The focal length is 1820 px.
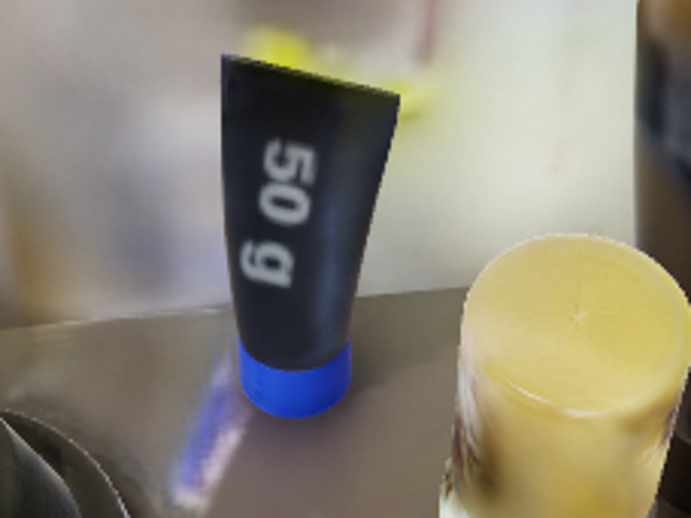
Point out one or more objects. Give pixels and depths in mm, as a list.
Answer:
- black squeeze tube (295, 249): 329 mm

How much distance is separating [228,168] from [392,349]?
0.07 metres

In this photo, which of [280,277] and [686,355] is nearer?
[686,355]

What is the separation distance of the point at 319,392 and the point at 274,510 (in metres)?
0.03

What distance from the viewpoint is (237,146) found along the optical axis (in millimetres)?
319

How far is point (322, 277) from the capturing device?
0.33m

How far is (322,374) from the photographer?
1.171 ft

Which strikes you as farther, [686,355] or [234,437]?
[234,437]

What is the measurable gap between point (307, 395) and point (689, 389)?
0.08 m

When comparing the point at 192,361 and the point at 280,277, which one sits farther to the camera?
the point at 192,361

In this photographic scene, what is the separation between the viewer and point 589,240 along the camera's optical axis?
0.24 m

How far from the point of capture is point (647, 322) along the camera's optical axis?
0.23 m

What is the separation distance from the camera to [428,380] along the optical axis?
1.224 feet

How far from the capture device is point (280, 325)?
0.34 metres

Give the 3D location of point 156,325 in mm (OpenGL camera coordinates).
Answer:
(-39, -14, -381)

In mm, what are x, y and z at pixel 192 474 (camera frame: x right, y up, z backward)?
(-30, -42, -359)

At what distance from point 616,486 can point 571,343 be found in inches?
0.88

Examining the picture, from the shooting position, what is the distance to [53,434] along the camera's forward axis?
1.119ft
